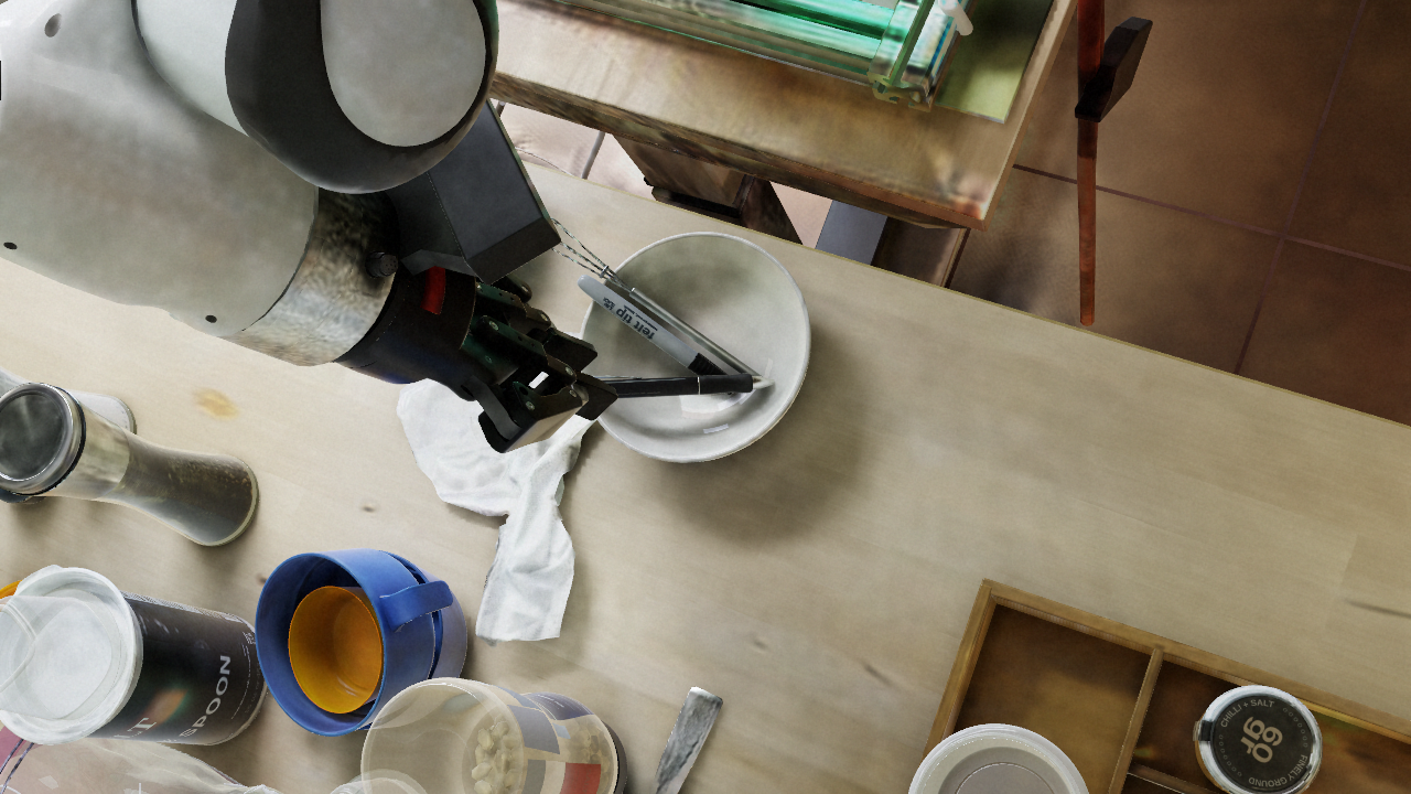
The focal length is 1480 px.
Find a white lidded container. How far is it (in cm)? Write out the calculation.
Location: (75, 643)
Endpoints: (63, 588), (63, 728)
Size in pixels = 728 - 588 = 140 px
Actual size ~ 7.7 cm
Depth = focal length * actual size / size in pixels = 1480 * 7.7 / 140 = 81.4 cm
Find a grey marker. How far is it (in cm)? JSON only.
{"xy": [624, 309], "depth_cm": 89.1}
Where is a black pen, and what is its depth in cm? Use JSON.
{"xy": [708, 385], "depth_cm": 88.3}
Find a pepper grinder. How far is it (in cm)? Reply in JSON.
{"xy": [111, 463], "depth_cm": 84.9}
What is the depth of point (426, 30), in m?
0.492
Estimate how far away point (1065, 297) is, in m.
1.799
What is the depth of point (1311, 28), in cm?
180.5
